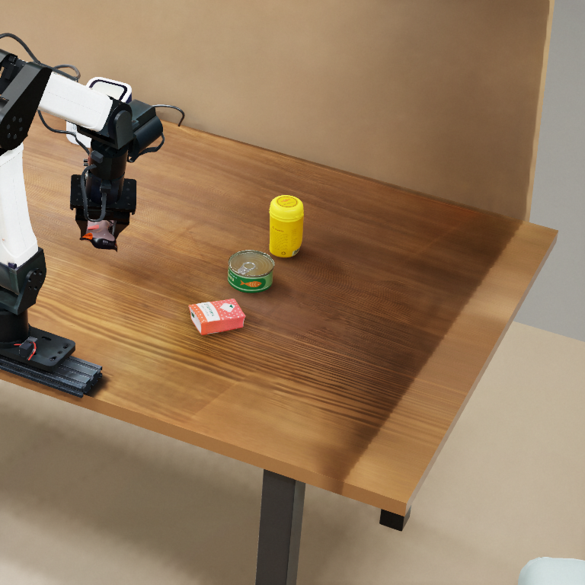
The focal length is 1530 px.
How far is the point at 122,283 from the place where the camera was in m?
2.461

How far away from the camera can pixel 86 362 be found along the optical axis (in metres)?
2.252

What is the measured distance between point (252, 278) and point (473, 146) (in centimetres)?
50.1

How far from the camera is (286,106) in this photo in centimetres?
279.2

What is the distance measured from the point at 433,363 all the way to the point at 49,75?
73.7cm

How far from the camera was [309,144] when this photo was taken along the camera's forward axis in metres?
2.814

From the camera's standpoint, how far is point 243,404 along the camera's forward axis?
2229 mm

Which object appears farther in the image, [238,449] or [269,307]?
[269,307]

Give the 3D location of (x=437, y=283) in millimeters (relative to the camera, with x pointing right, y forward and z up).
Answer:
(240, 2521, 14)

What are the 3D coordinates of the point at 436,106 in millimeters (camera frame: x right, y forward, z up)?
(250, 2662, 325)

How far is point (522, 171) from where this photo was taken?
265.8 cm

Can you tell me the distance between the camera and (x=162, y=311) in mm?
2405

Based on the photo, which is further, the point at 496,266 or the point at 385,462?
the point at 496,266

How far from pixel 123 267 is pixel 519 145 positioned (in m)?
0.713

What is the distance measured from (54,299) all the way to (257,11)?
67.1cm

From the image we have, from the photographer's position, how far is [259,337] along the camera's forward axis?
2365 millimetres

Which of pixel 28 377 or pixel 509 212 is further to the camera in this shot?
pixel 509 212
